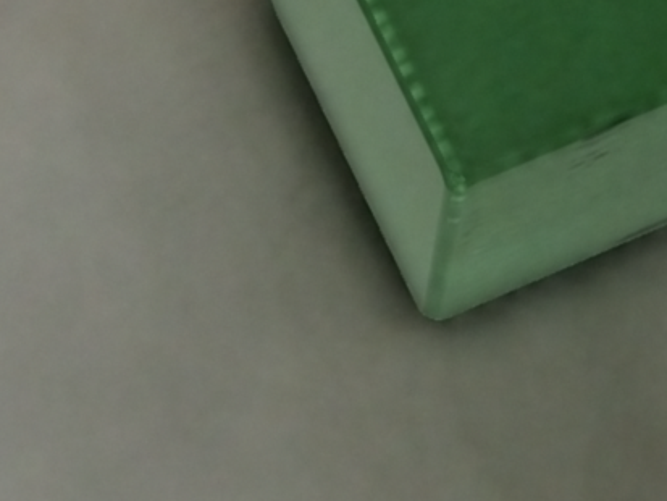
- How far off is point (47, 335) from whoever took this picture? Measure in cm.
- Approximately 29.3 cm
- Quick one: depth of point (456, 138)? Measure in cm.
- Approximately 25.1 cm
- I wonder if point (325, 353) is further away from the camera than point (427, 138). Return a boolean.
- True
